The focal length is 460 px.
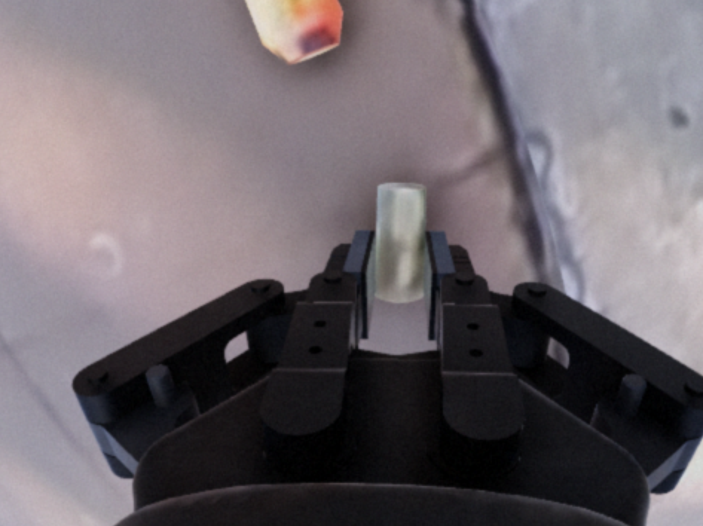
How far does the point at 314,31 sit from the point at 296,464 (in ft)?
0.38

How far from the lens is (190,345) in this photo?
0.09m

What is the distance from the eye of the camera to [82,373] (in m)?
0.08

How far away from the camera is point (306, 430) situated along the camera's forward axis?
0.196 feet

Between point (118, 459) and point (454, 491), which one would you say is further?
point (118, 459)

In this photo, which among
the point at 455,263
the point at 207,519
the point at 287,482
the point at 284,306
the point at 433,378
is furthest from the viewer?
the point at 455,263

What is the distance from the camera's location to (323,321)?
0.299 feet

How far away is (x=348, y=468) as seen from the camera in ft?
0.21

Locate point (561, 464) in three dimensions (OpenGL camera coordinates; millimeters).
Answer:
(31, -31, -60)

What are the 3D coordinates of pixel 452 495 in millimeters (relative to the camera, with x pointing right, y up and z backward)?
(7, -17, -30)

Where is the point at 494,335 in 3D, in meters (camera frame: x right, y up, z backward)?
(0.027, -0.014, -0.084)

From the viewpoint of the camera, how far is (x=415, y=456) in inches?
2.55

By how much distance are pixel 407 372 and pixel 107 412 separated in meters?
0.06

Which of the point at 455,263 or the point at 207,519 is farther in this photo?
the point at 455,263

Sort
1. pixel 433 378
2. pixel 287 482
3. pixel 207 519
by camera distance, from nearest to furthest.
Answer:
pixel 207 519
pixel 287 482
pixel 433 378

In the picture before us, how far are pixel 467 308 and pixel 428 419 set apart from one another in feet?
0.10

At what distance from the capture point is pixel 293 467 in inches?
2.44

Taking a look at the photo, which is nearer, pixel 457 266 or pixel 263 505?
pixel 263 505

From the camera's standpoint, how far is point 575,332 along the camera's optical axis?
0.298 feet

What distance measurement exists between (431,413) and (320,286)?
52 mm

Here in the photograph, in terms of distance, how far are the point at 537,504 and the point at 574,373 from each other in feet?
0.23

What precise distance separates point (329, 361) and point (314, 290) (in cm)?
3.8

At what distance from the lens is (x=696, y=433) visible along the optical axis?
0.07 metres
